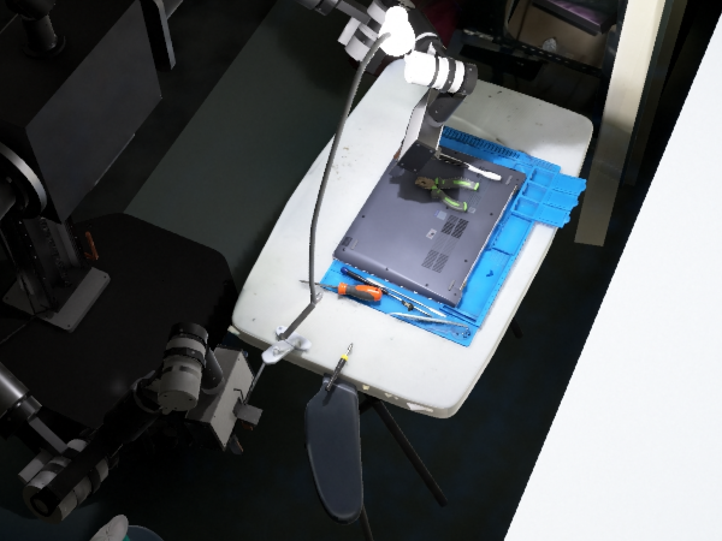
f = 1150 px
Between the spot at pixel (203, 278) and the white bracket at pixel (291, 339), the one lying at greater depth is the spot at pixel (203, 278).
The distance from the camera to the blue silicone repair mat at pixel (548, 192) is 227 centimeters.
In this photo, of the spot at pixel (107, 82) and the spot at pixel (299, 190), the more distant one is the spot at pixel (299, 190).
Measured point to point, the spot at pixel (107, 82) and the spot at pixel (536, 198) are 86 centimeters apart.
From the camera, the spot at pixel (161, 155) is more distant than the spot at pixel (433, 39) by 125 centimeters.
